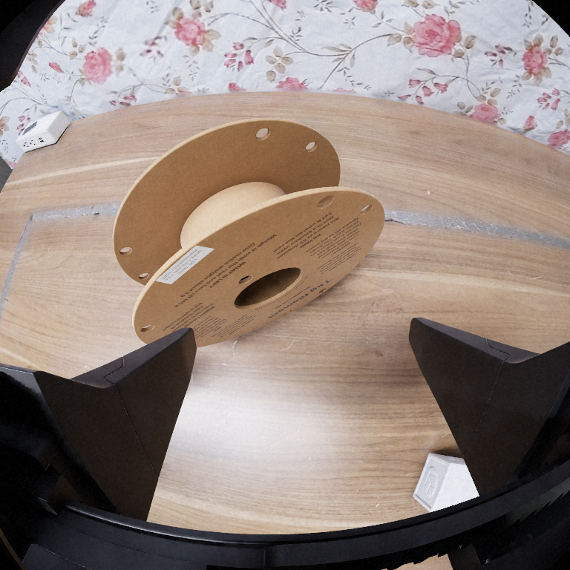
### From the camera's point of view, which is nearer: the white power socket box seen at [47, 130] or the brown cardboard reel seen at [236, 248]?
the brown cardboard reel

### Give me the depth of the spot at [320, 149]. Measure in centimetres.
approx. 19.7 cm

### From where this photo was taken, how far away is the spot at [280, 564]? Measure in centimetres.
approx. 2.2 cm

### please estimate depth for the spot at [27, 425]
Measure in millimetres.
approx. 39 mm

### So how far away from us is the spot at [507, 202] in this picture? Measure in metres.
approx. 0.348 m

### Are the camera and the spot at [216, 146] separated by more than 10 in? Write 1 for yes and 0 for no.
0

